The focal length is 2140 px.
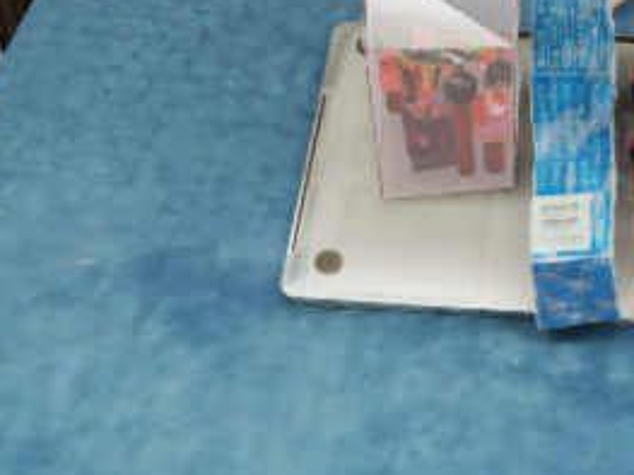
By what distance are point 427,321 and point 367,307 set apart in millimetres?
34

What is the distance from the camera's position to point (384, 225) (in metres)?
1.184

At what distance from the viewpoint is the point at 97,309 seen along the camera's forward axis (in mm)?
1182

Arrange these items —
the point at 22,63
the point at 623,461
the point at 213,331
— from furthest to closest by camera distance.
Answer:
the point at 22,63, the point at 213,331, the point at 623,461

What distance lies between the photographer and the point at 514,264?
1.158 m

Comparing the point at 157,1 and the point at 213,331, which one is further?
the point at 157,1

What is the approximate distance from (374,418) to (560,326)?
0.358 ft

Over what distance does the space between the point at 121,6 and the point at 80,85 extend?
6.9cm

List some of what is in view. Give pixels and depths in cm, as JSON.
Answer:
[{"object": "transparent pinkish box", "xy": [439, 78], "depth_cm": 112.4}]

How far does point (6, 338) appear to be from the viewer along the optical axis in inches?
46.28

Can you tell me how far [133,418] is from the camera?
3.722ft

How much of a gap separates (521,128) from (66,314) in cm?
27.8

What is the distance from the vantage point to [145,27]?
4.325 ft

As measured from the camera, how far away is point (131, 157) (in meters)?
1.251

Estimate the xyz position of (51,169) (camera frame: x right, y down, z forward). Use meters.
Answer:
(-0.155, -0.040, 1.251)

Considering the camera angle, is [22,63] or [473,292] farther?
[22,63]

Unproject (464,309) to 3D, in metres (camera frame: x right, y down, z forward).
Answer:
(0.079, 0.039, 1.149)

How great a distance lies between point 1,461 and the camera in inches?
44.29
